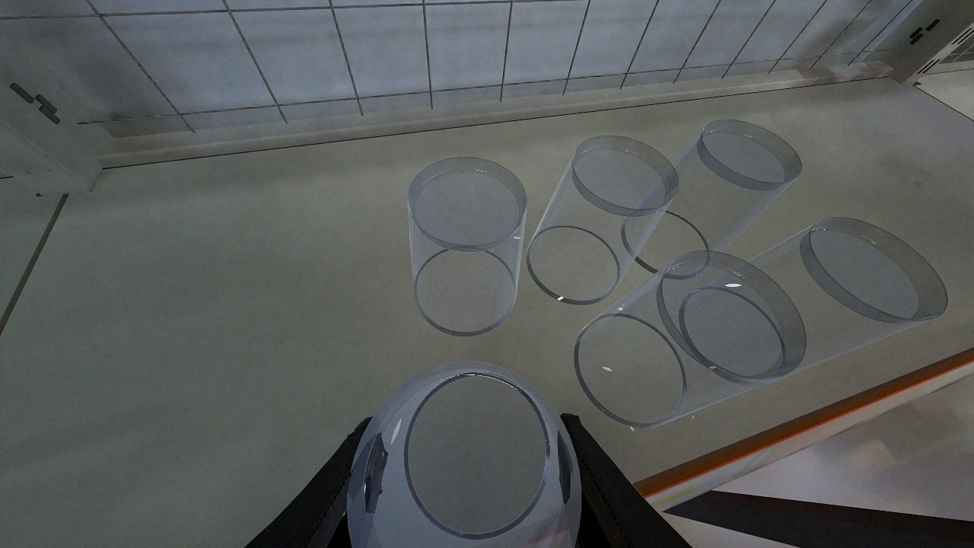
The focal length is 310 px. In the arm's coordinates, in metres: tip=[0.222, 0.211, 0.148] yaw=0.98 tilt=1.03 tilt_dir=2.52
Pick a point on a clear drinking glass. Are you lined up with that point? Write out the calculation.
Clear drinking glass: at (688, 354)
Spot straight below the gripper: (466, 442)
Error right in the image ≈ 0.077 m
Error up in the image ≈ 0.022 m
Image right, in the arm's axes = (cos(yaw), sin(yaw)) = (cos(0.98), sin(0.98)) = (0.557, 0.830)
Image up, in the arm's axes = (-sin(yaw), cos(yaw)) = (-0.830, 0.557)
Move = error right × image right + error up × image up = 0.077 × (0.557, 0.830) + 0.022 × (-0.830, 0.557) = (0.025, 0.076) m
Goal = tip + move = (0.222, 0.211) + (0.025, 0.076) = (0.247, 0.287) m
Distance to move = √(0.025² + 0.076²) = 0.080 m
Lined up (within 0.02 m)? 0.080 ≥ 0.02, so no
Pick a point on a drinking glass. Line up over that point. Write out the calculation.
Drinking glass: at (448, 195)
Spot straight below the gripper: (466, 442)
Error right in the image ≈ -0.010 m
Error up in the image ≈ 0.098 m
Image right, in the arm's axes = (cos(yaw), sin(yaw)) = (cos(0.98), sin(0.98)) = (0.557, 0.830)
Image up, in the arm's axes = (-sin(yaw), cos(yaw)) = (-0.830, 0.557)
Move = error right × image right + error up × image up = -0.010 × (0.557, 0.830) + 0.098 × (-0.830, 0.557) = (-0.087, 0.046) m
Goal = tip + move = (0.222, 0.211) + (-0.087, 0.046) = (0.135, 0.257) m
Distance to move = √((-0.087)² + 0.046²) = 0.098 m
Lined up before moving (within 0.02 m)? 0.098 ≥ 0.02, so no
